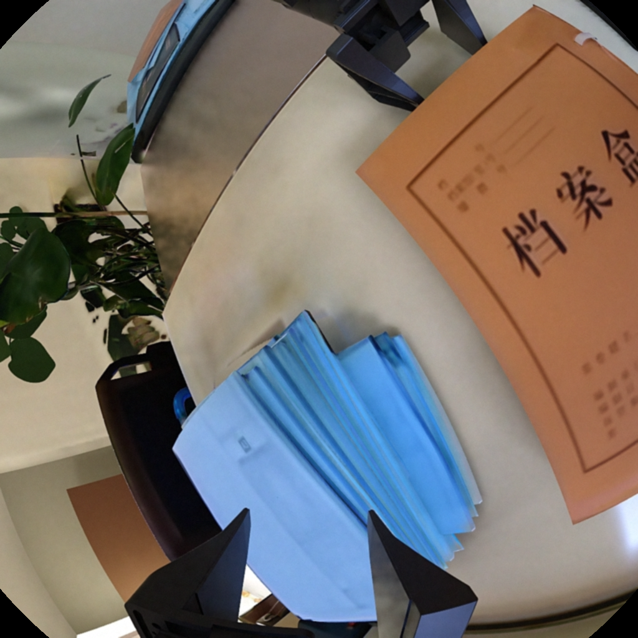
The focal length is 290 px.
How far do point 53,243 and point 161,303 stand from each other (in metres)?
0.396

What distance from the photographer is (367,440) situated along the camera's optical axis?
232 millimetres

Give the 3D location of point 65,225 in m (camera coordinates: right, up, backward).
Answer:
(-0.721, 0.266, -0.562)

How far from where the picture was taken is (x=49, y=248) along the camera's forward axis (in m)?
0.415

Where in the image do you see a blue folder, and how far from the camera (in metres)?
[453, 518], 0.204 metres

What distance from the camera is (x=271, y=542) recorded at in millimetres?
239

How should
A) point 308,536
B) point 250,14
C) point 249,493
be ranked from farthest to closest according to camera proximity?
point 250,14, point 249,493, point 308,536

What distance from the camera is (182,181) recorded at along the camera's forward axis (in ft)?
1.628

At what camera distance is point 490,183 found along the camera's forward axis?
0.449 ft

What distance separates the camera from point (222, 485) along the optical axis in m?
0.259

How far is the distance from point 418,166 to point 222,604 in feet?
0.843

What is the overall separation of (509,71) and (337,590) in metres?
0.461

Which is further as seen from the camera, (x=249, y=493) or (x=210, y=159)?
(x=210, y=159)

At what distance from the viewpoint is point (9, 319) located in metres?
0.358

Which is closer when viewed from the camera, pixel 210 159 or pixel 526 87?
pixel 526 87

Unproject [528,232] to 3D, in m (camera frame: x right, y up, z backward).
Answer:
(0.119, 0.049, -0.128)

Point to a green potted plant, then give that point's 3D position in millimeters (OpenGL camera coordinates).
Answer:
[19,308], at (-633, 23, -371)

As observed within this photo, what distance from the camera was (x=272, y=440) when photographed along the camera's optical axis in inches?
8.11

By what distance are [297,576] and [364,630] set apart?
0.321 metres
